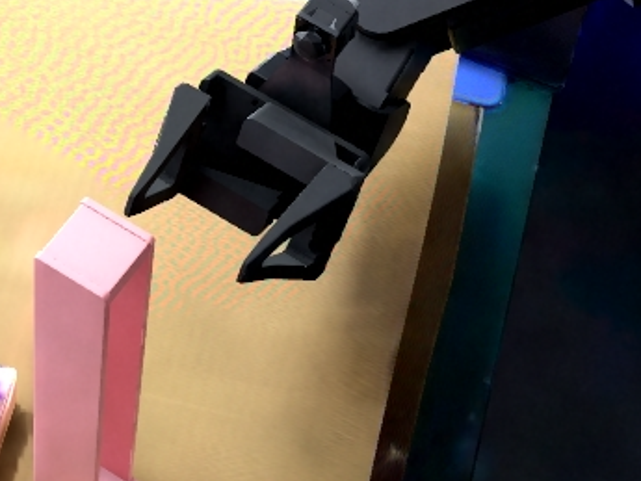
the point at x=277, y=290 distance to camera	48.3 in
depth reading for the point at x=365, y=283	48.4 in
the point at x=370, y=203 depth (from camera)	49.4 in
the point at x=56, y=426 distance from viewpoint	40.7 in
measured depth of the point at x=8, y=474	45.4 in
